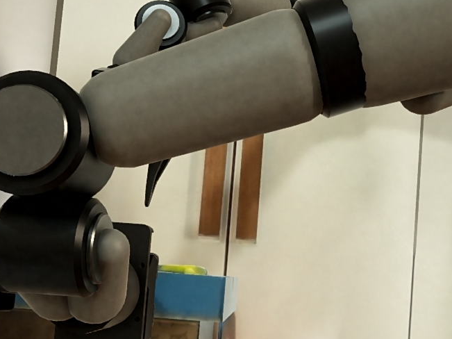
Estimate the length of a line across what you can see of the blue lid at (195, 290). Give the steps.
True span ≈ 4.2 cm
Edge pixels: (193, 320), (197, 274)
Span in the image = √((197 - 193)² + (320 - 274)²) = 46 px
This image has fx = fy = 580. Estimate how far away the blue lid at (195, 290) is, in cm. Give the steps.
Depth = focal length × true span / span in the image = 580 × 4.2 / 46 = 53.0 cm
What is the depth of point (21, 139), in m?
0.29
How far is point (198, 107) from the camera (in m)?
0.29
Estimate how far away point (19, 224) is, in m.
0.31
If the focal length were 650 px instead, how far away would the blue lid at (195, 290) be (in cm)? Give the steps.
Depth = focal length × true span / span in the image = 650 × 4.2 / 46 = 59.3 cm
